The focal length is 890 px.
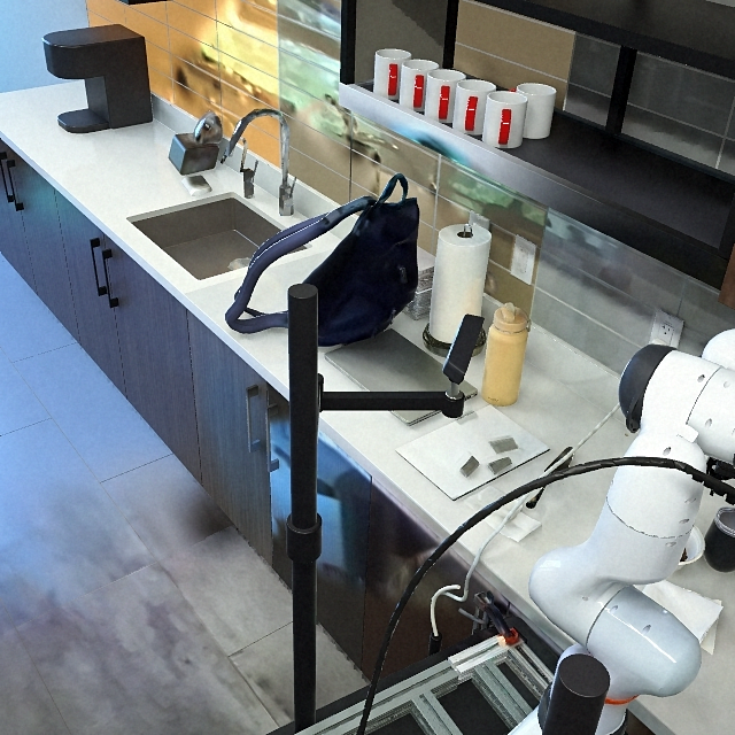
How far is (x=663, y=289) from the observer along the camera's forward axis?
6.411ft

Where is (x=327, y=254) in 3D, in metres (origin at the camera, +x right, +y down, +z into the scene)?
(-0.125, -0.358, 2.826)

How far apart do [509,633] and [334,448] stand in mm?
692

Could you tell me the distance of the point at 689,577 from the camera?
1.75m

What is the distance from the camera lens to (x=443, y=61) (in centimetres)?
224.4

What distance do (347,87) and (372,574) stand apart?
3.840 feet

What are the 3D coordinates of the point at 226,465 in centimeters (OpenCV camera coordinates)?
(-43.7, 30.5, 277.4)

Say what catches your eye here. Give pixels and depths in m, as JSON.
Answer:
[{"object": "flat white board", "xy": [477, 464], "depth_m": 1.983}, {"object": "dark blue backpack", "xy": [389, 271], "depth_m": 2.326}, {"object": "cupboard door", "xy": [161, 391], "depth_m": 3.055}, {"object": "yellow water bottle", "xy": [503, 377], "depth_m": 2.141}, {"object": "paper towel roll", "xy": [453, 267], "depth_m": 2.211}]

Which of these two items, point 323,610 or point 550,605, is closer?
point 550,605

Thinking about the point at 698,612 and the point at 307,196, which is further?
the point at 307,196

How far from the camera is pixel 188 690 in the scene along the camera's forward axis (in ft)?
8.16

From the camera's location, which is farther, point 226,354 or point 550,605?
point 226,354

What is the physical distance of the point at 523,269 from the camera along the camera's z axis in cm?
228.1

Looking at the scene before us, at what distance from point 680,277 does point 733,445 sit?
2.989ft

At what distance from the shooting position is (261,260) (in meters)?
2.36

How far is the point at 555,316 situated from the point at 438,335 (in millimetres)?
303

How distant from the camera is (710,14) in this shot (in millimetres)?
1565

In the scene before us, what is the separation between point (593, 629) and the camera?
1195mm
